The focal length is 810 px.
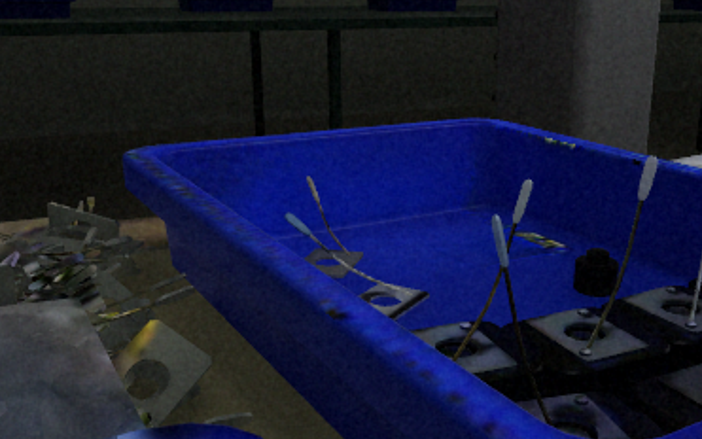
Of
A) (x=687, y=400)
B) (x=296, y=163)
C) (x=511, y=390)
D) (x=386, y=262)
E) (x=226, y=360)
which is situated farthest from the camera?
(x=296, y=163)

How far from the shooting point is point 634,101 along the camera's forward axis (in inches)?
36.15

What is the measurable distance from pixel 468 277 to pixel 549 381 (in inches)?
6.10

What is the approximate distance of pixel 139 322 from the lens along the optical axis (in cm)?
36.4

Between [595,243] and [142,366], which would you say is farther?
[595,243]

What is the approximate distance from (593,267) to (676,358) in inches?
4.19

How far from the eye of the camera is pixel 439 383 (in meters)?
0.190

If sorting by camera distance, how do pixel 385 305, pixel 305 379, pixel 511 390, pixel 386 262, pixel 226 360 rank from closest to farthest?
pixel 511 390 < pixel 305 379 < pixel 226 360 < pixel 385 305 < pixel 386 262

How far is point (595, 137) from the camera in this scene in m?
0.891

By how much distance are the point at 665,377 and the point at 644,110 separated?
0.742 metres

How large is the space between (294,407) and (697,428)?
168mm

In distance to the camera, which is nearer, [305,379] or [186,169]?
[305,379]

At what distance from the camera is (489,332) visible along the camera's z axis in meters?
0.297

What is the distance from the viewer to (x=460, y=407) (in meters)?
0.179

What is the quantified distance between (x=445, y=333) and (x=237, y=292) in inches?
3.99

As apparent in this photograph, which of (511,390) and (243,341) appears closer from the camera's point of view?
(511,390)

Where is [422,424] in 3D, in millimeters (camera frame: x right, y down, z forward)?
(17, 49, 191)

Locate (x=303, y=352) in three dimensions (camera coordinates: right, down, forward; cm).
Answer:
(-1.7, 4.8, 29.3)

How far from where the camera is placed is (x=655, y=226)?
427mm

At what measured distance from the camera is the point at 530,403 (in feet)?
0.794

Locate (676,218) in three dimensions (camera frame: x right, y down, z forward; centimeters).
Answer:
(17.2, -0.1, 41.3)

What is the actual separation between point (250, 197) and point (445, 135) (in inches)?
5.65

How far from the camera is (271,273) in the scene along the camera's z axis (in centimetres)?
26.9
